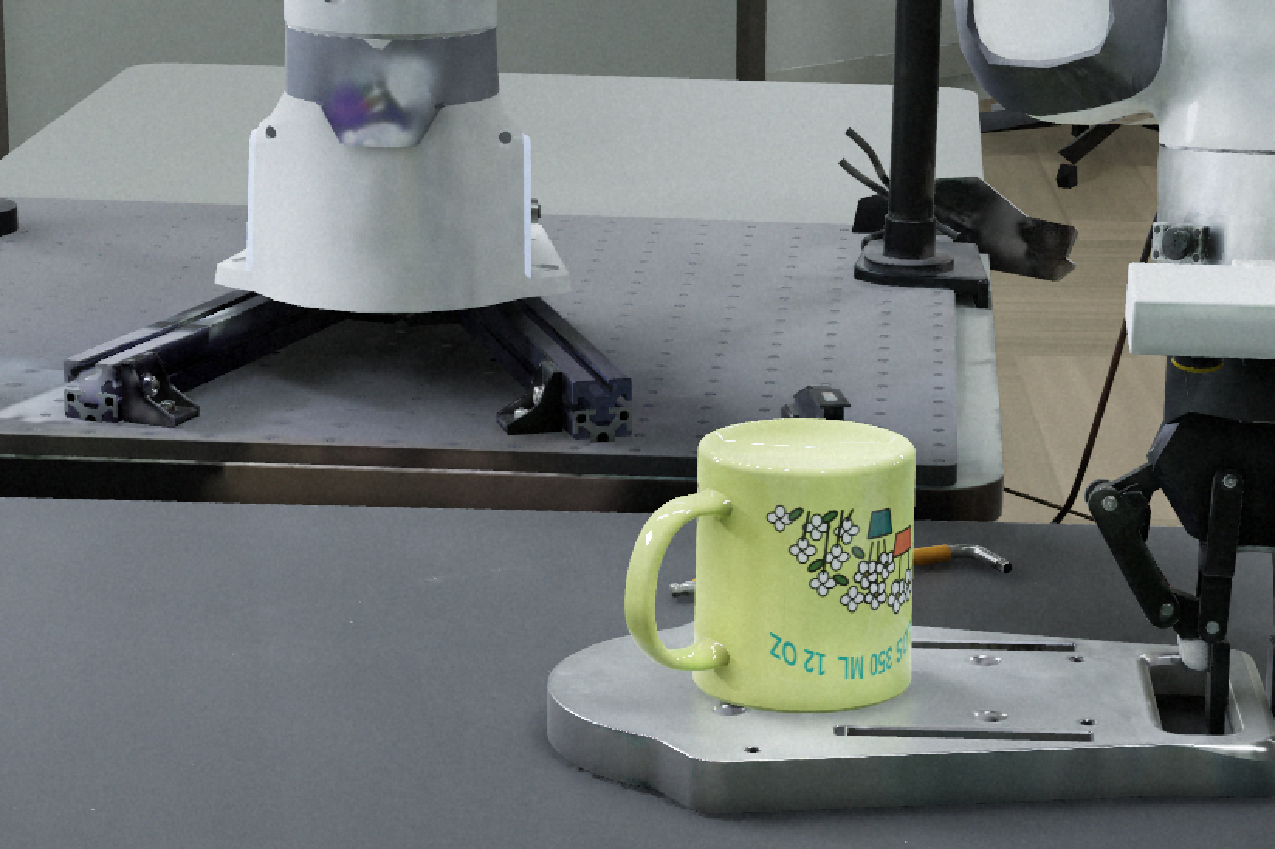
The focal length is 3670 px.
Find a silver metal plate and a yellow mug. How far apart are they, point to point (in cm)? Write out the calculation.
Silver metal plate: pixel (951, 708), depth ≈ 141.1 cm
Yellow mug: pixel (780, 561), depth ≈ 138.7 cm
Difference in the image plane ≈ 8.7 cm
Depth difference = 141.1 − 138.7 = 2.4 cm
Straight-line distance = √(difference in the image plane² + depth difference²) = √(8.7² + 2.4²) = 9.0 cm
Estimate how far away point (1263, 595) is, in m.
1.642
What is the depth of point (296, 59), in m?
1.896
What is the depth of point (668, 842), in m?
1.325
